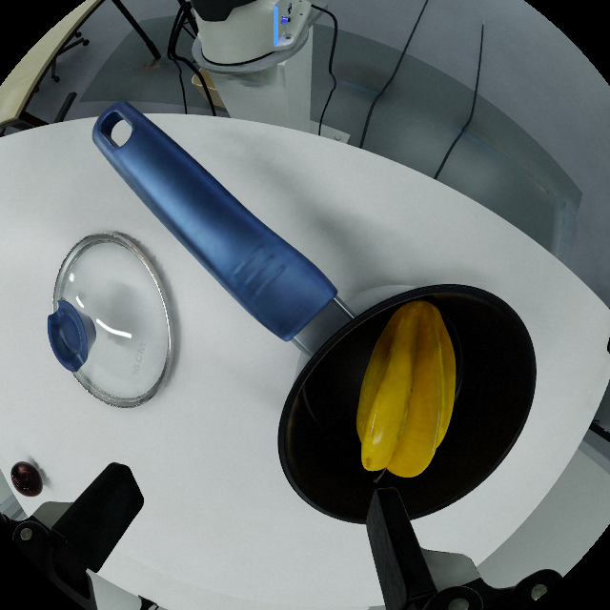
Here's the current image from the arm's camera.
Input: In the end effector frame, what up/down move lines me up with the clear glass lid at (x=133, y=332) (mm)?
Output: up 25
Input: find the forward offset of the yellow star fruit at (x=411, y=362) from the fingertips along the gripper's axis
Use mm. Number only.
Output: 83
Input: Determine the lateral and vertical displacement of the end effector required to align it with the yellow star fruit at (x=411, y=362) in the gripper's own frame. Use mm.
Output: right 88 and up 14
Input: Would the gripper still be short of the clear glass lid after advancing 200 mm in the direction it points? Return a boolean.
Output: false
